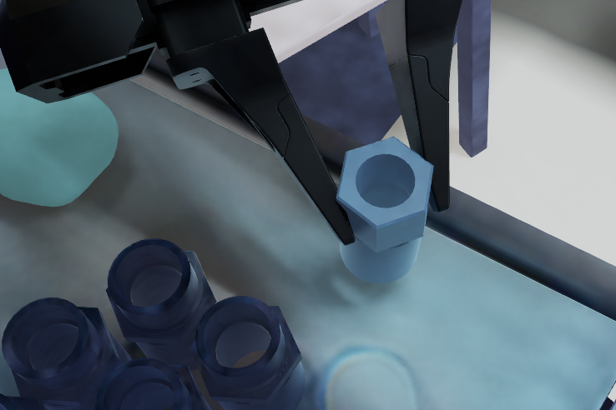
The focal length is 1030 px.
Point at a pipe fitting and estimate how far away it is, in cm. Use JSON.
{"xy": [269, 332], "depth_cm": 33.1}
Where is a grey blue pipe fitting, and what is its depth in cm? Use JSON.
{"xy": [391, 241], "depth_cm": 32.8}
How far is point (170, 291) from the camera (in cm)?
37.0
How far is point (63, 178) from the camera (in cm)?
37.8
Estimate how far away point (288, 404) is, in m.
0.350
